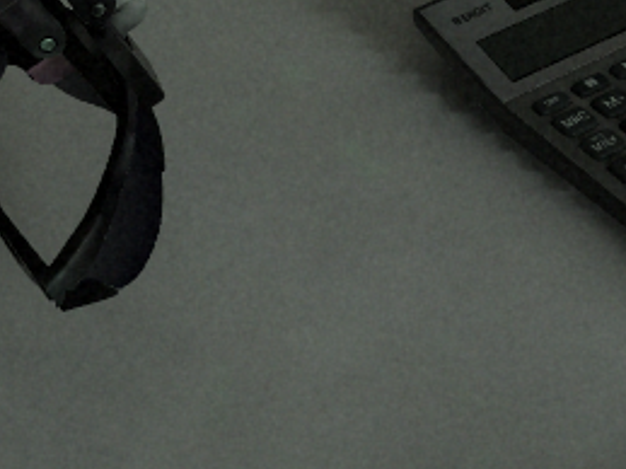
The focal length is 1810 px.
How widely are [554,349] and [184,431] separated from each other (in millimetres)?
118

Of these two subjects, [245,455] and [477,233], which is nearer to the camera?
[245,455]

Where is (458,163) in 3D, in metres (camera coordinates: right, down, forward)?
(0.050, -0.025, 0.638)

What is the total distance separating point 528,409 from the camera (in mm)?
551

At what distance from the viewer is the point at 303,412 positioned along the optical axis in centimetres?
55.0

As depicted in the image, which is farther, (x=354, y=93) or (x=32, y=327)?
(x=354, y=93)

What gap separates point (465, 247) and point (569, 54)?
0.096 meters

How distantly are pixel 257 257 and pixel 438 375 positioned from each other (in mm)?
78

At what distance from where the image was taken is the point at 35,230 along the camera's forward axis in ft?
2.009

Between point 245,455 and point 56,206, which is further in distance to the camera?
point 56,206

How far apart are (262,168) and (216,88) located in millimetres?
50

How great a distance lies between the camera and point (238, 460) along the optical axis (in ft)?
1.756

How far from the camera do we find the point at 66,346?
57.1cm

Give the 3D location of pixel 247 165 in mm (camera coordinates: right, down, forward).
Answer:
(-23, -24, 638)

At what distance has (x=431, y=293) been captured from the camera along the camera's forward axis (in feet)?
1.932

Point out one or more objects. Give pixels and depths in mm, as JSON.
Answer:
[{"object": "calculator", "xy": [590, 105], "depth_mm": 640}]

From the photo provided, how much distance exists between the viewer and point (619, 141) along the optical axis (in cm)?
62.4

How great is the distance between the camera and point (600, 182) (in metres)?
0.612
